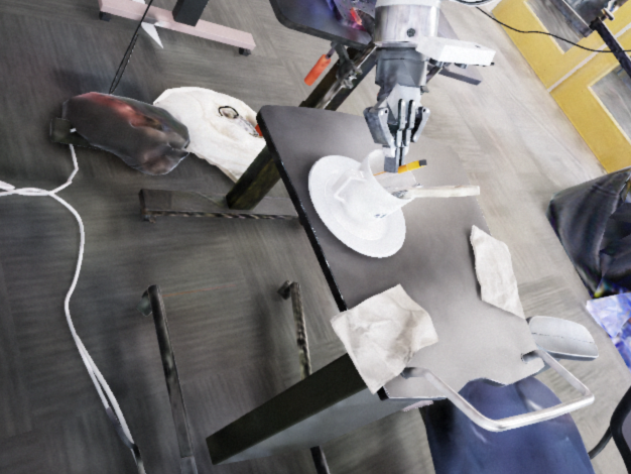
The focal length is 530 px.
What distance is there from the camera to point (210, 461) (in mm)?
1223

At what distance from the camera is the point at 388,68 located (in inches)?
28.38

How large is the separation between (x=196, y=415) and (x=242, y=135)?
878 mm

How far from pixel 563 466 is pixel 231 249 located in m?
0.994

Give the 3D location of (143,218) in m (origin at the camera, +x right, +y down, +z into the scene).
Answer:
(-0.469, -0.051, 1.425)

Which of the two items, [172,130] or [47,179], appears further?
[172,130]

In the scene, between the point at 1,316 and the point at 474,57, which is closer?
the point at 474,57

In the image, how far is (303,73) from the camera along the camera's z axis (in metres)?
2.313

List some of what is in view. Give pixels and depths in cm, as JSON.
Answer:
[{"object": "beige paper napkin", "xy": [393, 325], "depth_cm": 74.8}, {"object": "paintbrush", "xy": [455, 190], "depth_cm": 72.1}, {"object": "dark bag", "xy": [105, 124], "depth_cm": 142.3}]

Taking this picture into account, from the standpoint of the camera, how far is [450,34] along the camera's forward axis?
130.2 cm

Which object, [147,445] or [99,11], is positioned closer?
[147,445]

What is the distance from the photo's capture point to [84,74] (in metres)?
1.595

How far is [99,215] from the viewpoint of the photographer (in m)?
1.379

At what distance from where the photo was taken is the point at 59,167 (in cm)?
138.3

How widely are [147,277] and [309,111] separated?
0.702 meters

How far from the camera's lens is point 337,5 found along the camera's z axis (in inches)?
39.38

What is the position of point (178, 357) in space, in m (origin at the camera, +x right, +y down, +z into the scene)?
(-0.338, 0.297, 1.306)

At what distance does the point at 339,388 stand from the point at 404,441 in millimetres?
856
